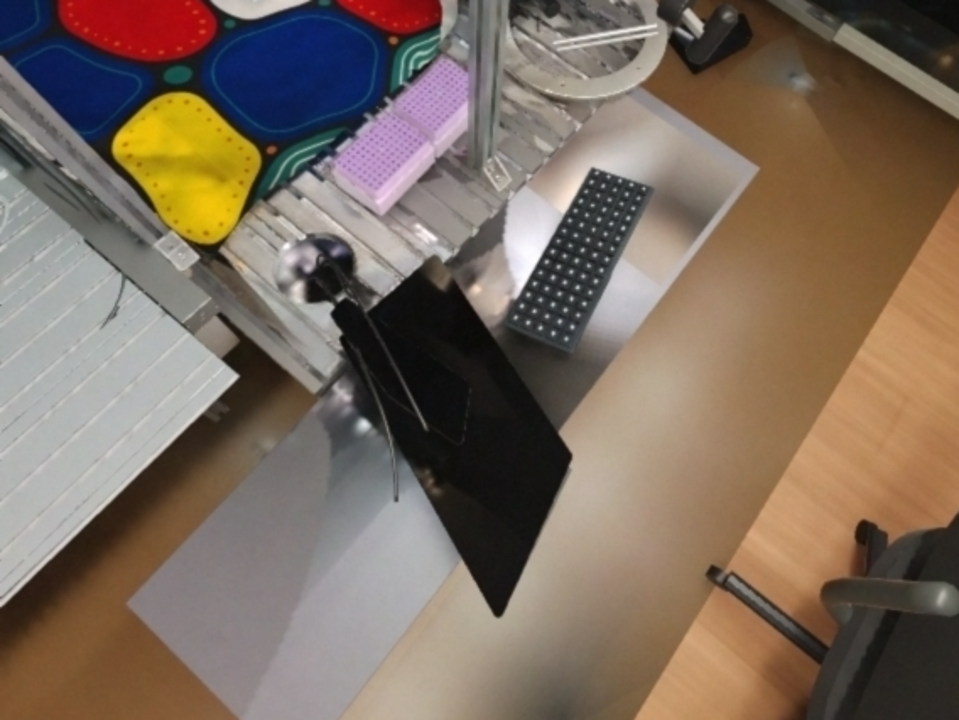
Determine whether the keyboard at (581, 232) is narrower than 5.3 inches. (Y/N) Y.
Camera-to-black panel at (446, 413) range? That's 30.9 inches.
What distance separates the keyboard at (581, 232) from the camera? Roughly 37.0 inches.
